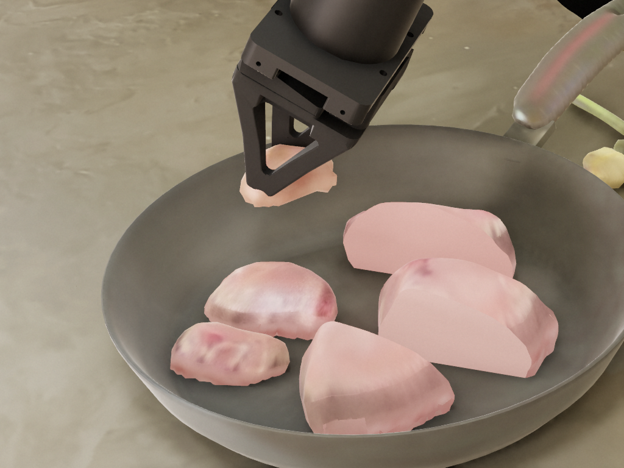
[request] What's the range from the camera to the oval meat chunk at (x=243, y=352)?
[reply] 0.949 m
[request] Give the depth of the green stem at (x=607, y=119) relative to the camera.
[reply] 1.131 m
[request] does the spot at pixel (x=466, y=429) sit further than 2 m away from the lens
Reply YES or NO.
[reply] NO
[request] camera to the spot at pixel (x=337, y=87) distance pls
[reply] 0.896 m
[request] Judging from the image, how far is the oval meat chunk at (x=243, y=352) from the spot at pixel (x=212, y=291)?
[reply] 0.082 m
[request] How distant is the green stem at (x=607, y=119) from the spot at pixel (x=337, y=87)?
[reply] 0.284 m
